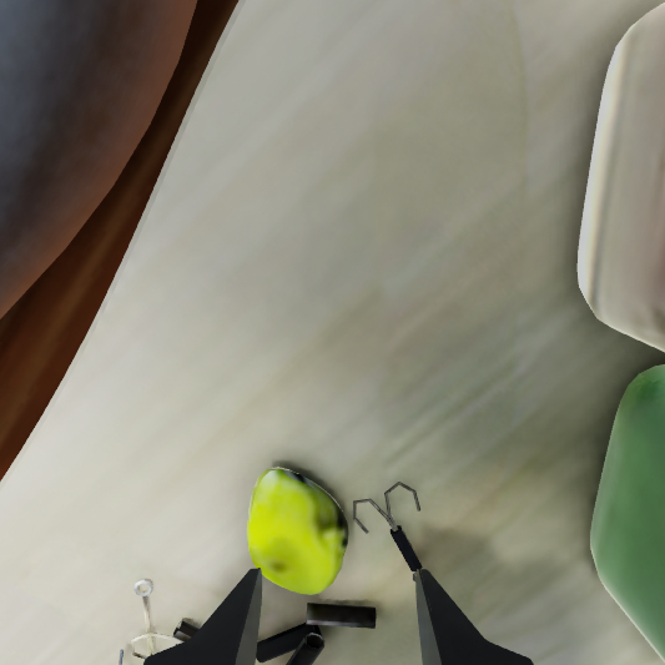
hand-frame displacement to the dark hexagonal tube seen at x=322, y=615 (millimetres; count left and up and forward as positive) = +4, -30, +29
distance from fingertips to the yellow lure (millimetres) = 24
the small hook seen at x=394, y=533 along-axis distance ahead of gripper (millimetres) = 30
